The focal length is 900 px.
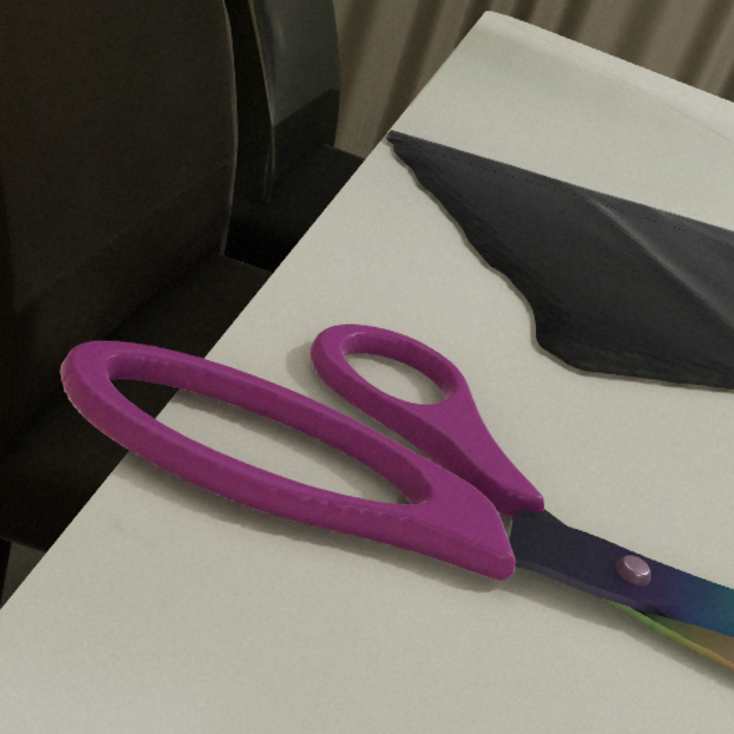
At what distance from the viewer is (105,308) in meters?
0.80

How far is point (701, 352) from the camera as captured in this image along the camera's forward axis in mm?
358

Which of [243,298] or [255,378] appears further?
[243,298]

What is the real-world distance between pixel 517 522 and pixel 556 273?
198 mm

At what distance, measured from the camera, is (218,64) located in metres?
0.95

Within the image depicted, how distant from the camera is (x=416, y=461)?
218 mm

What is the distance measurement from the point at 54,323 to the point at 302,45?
0.83 metres

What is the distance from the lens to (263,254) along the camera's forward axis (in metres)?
1.19

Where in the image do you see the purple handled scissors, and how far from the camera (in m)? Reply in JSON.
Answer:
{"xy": [605, 571], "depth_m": 0.206}

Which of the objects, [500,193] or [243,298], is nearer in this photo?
[500,193]

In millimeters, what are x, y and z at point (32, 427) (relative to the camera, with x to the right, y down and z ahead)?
(-241, 44, 684)

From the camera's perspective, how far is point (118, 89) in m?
0.74

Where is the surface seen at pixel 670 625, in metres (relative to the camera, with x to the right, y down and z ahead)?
(0.070, 0.059, 0.199)

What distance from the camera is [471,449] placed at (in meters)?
0.23

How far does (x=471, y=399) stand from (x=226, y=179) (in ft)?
2.64

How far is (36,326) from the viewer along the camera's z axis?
0.66m

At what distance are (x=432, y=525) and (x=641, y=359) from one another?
166 mm

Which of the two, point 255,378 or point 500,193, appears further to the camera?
point 500,193
